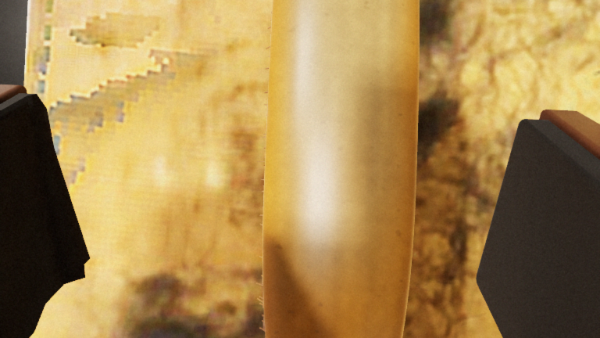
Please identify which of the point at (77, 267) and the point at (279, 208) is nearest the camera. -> The point at (77, 267).
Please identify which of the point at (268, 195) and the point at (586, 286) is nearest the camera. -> The point at (586, 286).
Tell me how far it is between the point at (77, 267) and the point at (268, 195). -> 42mm.
